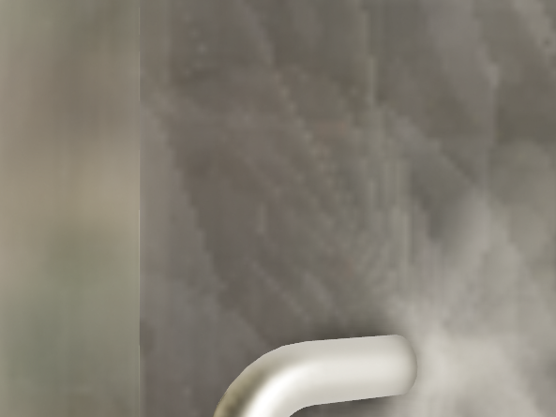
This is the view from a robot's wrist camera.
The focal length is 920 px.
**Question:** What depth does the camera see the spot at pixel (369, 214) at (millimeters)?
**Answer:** About 131 mm

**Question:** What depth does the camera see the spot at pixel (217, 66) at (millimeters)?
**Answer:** About 168 mm

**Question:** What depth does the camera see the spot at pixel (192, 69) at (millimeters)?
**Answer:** About 175 mm

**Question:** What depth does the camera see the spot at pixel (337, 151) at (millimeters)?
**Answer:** About 137 mm

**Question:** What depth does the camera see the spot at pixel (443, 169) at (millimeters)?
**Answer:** About 119 mm

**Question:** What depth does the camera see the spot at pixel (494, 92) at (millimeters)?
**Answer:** About 112 mm

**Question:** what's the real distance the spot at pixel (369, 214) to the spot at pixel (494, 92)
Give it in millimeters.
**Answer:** About 27 mm

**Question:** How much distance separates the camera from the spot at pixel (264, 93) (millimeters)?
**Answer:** About 154 mm

